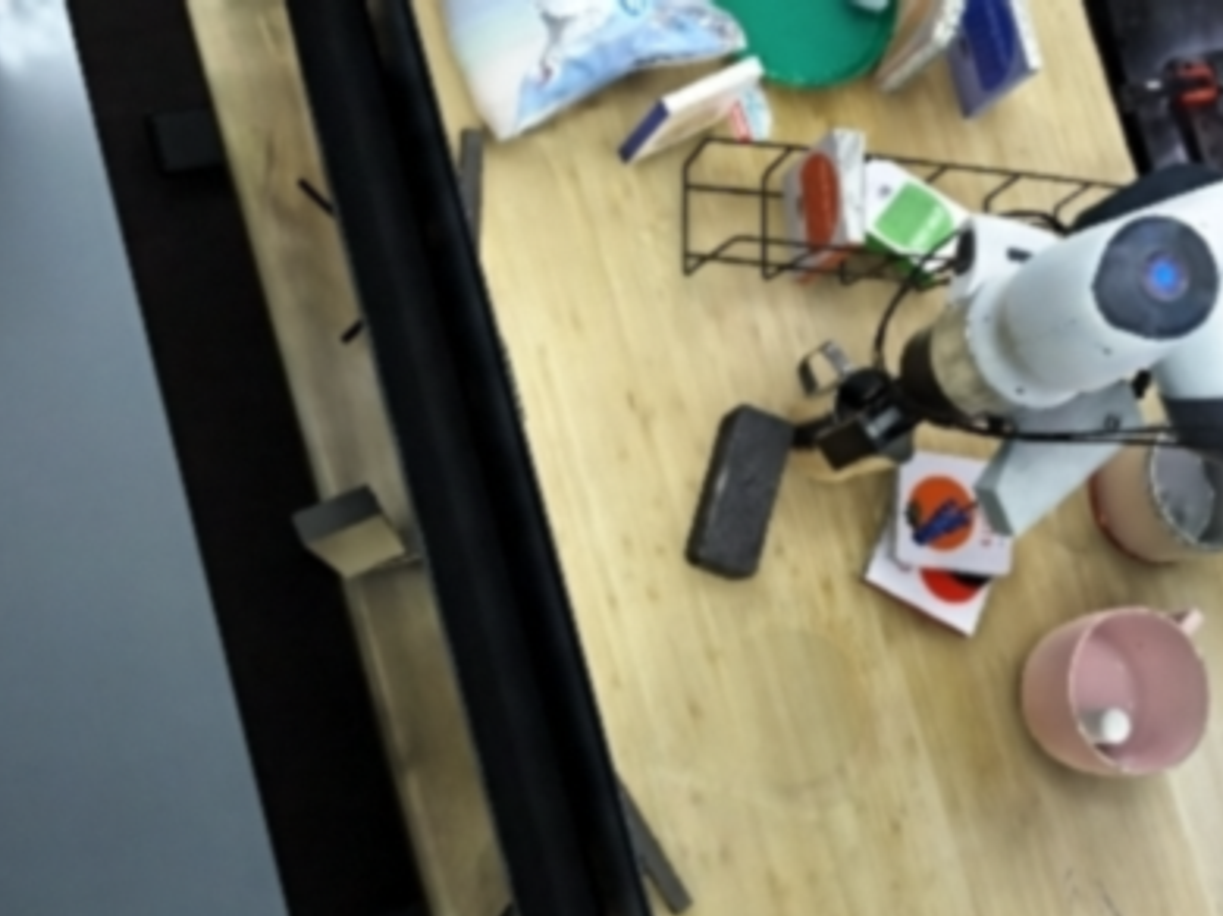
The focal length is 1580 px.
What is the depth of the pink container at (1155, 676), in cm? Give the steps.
True span ≈ 14.2 cm
Edges: (1023, 691), (1210, 691)
Span in pixels = 1210 − 1023 = 187 px
Depth = focal length × true span ÷ span in pixels = 1580 × 14.2 ÷ 187 = 120.0 cm
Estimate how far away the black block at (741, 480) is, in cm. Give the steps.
True span ≈ 13.0 cm
Edges: (716, 576), (761, 410)
Span in pixels = √((761 − 716)² + (576 − 410)²) = 172 px
Depth = focal length × true span ÷ span in pixels = 1580 × 13.0 ÷ 172 = 119.4 cm
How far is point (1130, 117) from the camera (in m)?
1.43
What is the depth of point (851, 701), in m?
1.21
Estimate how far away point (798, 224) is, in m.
1.24
